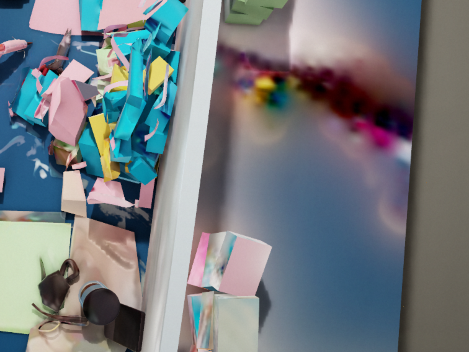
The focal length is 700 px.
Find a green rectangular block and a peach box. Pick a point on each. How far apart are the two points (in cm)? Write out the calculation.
Green rectangular block: at (241, 5), depth ≈ 159.5 cm
Peach box: at (71, 203), depth ≈ 152.9 cm
Offset in the image plane ≈ 58.2 cm
Depth offset = 159.5 - 152.9 = 6.6 cm
Straight-line distance = √(offset in the image plane² + depth offset²) = √(58.2² + 6.6²) = 58.6 cm
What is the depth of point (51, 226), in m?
1.55
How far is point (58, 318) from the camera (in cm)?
151.3
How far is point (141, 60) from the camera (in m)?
1.37
